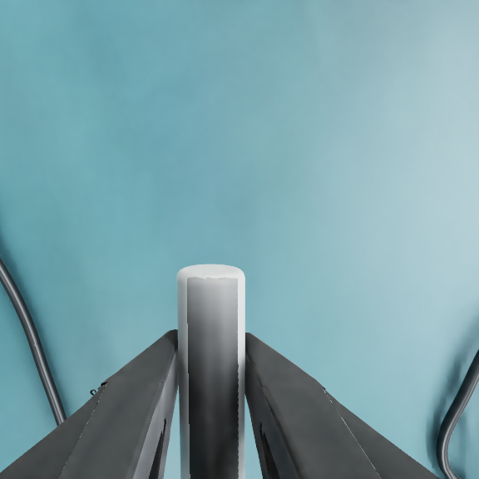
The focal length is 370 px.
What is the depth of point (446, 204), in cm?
18.3
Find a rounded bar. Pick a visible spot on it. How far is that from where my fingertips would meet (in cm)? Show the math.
Where the fingertips would meet: at (210, 352), depth ≈ 9.6 cm
Rounded bar: at (202, 301), depth ≈ 8.0 cm
Ahead = object depth - fingertip depth = 8.0 - 9.6 = -1.6 cm
Right of the fingertips ≈ -0.2 cm
Down from the fingertips ≈ -1.6 cm
Distance = sqrt(ahead^2 + right^2 + down^2) = sqrt((-1.6)^2 + (-0.2)^2 + (-1.6)^2) = 2.3 cm
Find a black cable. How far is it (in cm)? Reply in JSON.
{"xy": [466, 388], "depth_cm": 17.9}
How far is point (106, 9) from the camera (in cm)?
17.6
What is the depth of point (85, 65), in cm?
17.8
